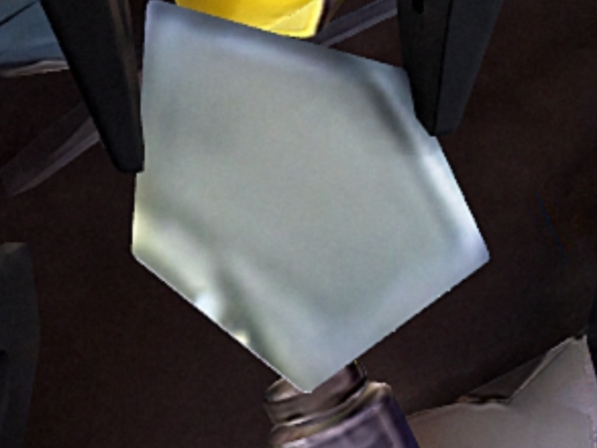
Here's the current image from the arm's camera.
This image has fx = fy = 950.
please estimate depth for the spot at <382, 214>
I need it in centimeters. Tell me briefly.
Answer:
It's about 12.4 cm away.
What distance separates the spot at <577, 365> from the camera? I need it in centimeters. Tell me briefly.
Answer:
About 122.2 cm.
distance the spot at <286, 341> and the spot at <382, 214>
I need it in centimeters. Tell me briefly.
Answer:
They're about 2.1 cm apart.
How far is the spot at <23, 408> from where the picture was taken? I need it in centimeters. Tell me briefly.
Answer:
It's about 10.9 cm away.
What is the Euclidean distance between the spot at <443, 192> and the spot at <186, 190>? I need it in centimeters. Tell me briefly.
Answer:
That's roughly 3.4 cm.
Tell me how far into the scene the spot at <286, 341> sits, measured from the camera. I need it in centimeters. Tell me briefly.
Answer:
I'd say 11.9 cm.
What is the depth value of the spot at <443, 192>? I need it in centimeters. Tell me briefly.
Answer:
It's 12.6 cm away.
The spot at <186, 190> is how far from the camera? I need it in centimeters. Tell me briefly.
Answer:
Roughly 12.4 cm from the viewpoint.
